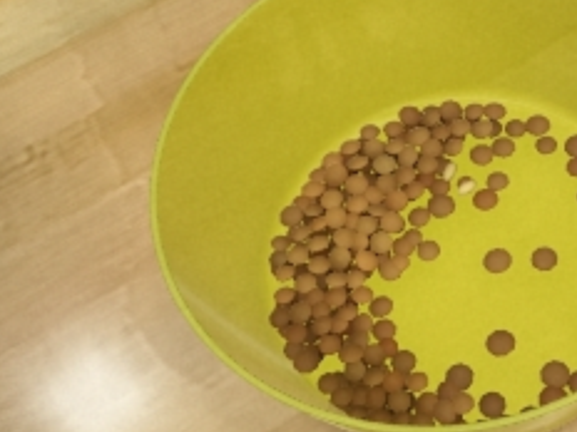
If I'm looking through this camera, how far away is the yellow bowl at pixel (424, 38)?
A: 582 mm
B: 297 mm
B
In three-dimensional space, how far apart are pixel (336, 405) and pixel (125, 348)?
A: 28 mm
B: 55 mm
B
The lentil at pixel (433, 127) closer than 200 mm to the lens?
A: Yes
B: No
B
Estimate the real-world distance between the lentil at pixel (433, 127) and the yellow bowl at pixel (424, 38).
22 mm.
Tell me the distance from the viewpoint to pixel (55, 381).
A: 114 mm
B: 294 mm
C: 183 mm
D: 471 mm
B
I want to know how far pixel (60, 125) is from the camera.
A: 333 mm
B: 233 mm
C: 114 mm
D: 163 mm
A
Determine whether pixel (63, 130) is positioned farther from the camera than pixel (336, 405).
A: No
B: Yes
B
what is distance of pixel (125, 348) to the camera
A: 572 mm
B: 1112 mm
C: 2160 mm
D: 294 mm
D
